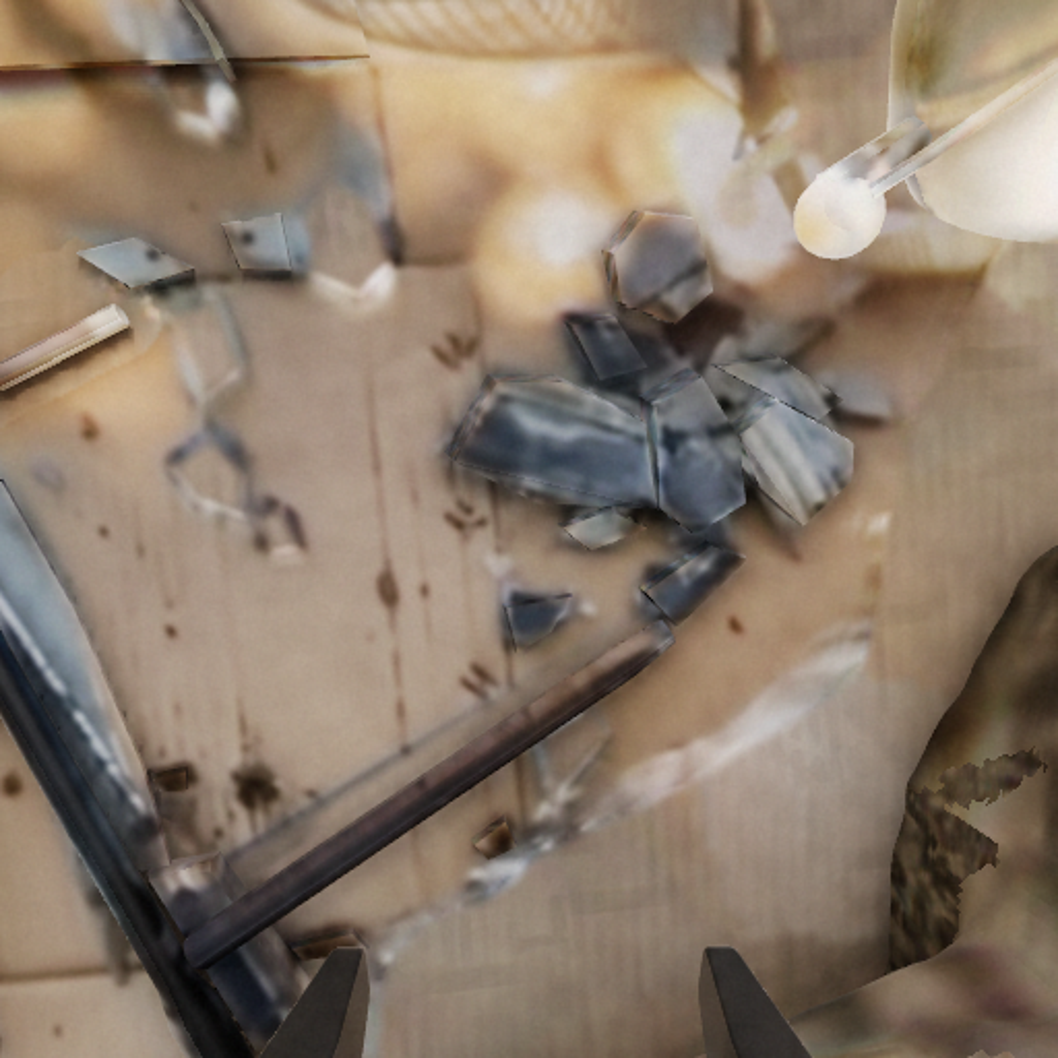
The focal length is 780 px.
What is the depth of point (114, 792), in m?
0.323
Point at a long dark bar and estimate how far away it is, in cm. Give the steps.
Pixel: (368, 829)
Endpoints: (186, 958), (669, 628)
Size in pixels = √((669 - 186)² + (958 - 628)²) = 585 px
True size ≈ 23.1 cm
Distance from the camera = focal length × true size / size in pixels = 780 × 23.1 / 585 = 30.8 cm
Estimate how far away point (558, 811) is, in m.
0.342
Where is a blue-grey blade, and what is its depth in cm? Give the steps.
Pixel: (46, 606)
Endpoints: (57, 730), (114, 696)
Size in pixels = √((114 - 57)² + (730 - 696)²) = 66 px
True size ≈ 2.8 cm
Distance from the camera = focal length × true size / size in pixels = 780 × 2.8 / 66 = 33.1 cm
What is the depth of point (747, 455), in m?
0.326
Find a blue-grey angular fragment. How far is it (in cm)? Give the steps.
Pixel: (577, 457)
Endpoints: (471, 401), (654, 493)
Size in pixels = √((654 - 471)² + (493 - 401)²) = 205 px
True size ≈ 8.5 cm
Distance from the camera = focal length × true size / size in pixels = 780 × 8.5 / 205 = 32.3 cm
